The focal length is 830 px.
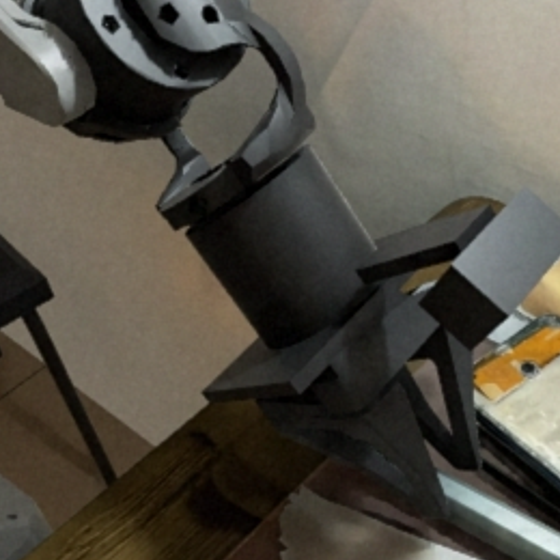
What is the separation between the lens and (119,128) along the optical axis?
30.0 cm

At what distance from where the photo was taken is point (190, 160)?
0.342 meters

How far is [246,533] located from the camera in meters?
0.359

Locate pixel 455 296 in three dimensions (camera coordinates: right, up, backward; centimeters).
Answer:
(5.1, -0.5, -24.0)

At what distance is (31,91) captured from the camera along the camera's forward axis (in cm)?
27.8

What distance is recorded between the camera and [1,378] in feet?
4.901

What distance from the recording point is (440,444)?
1.167 ft

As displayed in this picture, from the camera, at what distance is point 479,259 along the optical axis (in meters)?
0.237

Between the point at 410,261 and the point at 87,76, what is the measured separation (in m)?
0.118

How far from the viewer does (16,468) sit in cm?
133.6

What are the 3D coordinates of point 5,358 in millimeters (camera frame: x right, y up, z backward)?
(-503, -149, -1530)

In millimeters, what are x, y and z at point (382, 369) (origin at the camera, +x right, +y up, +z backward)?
(37, -33, -296)

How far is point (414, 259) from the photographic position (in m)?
0.259
